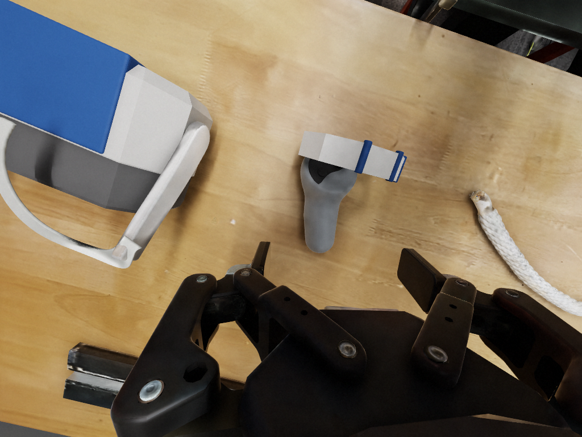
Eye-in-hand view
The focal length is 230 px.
* **depth reading for the blue white block at pixel [66, 131]:** 0.15 m
* **nearest to cam (the hand controller at pixel [323, 155]|the spot at pixel [567, 152]):** the hand controller at pixel [323, 155]
* **the white rope at pixel [501, 236] depth:** 0.25 m
* **the spot at pixel [172, 79] compared to the spot at pixel [215, 312], nearer:** the spot at pixel [215, 312]
* **proximity winner the spot at pixel [581, 390] vs the spot at pixel [93, 338]:** the spot at pixel [581, 390]
* **the spot at pixel [378, 300] observed depth:** 0.28 m
* **Euclidean the hand controller at pixel [323, 155]–the white rope at pixel [501, 236]:** 0.23 m
* **the blue white block at pixel [66, 131]–the spot at pixel [93, 338] distance:** 0.26 m
